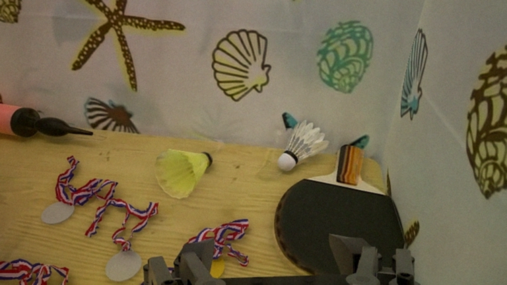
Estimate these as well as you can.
What side-to-side motion aligns the claw with the yellow shuttlecock located at x=174, y=177 in meters? A rough figure will do.

Left 0.13 meters

What lateral and vertical jog brings the TCP onto the line toward the white shuttlecock located at x=307, y=136 in meters? A rough figure will do.

Right 0.07 meters, then up 0.07 meters

Lining up with the gold medal located at x=220, y=241 — what's the left/right and up/down move for the gripper in meters? A rough figure will do.

Left 0.05 meters, then down 0.06 meters

how much further forward from fingertips to the yellow shuttlecock located at x=174, y=177
Report lengths in meters. A rough figure will do.

Approximately 0.27 meters

Ignoring left-right and up-down, how far ahead of the fingers along the approach axis is the silver medal located at x=128, y=268 in meters? A rough figure will do.

Approximately 0.15 meters

Estimate how far the silver medal located at x=128, y=268 sits to the left or right of the gripper tips. Report lengths in meters. A rough figure will do.

Left 0.15 meters

Tell me how far the end effector's fingertips are from the spot at x=378, y=202. Report lengths in meters. A rough figure will do.

Approximately 0.28 meters

